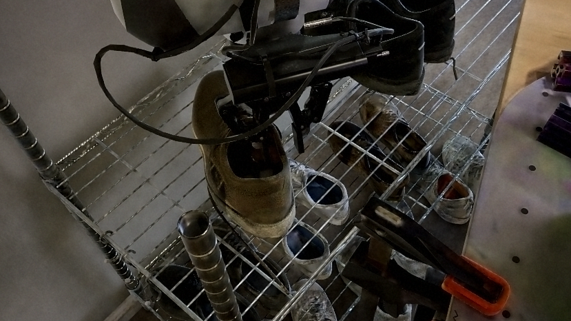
How far does the wire shoe rack located at 189,229 sit from the brown shoe located at 245,194, in inches? Answer in a sentence. My estimate is 10.1 in.
the depth at the brown shoe located at 245,194, in inches? Answer in a sentence. It's roughly 24.6 in from the lens.
Is the wire shoe rack located at 189,229 at less than 6.1 in from the camera? Yes or no? No.
Out of the surface at 173,210 and the surface at 198,90, which one is the farther away? Answer in a sentence. The surface at 173,210 is the farther one.
How far does the camera sit from the surface at 527,162, in inches? Tell me briefly. 15.1 in.
what is distance between the surface at 471,153 and the surface at 224,260
I need it in inches. Tell me briefly. Roughly 28.9 in in a straight line.
How far off is the surface at 415,262 from whoever took this picture, in inches? Tell me briefly. Looks like 45.9 in.
the depth at the surface at 492,29, in inches? Answer in a sentence. It's 68.6 in away.
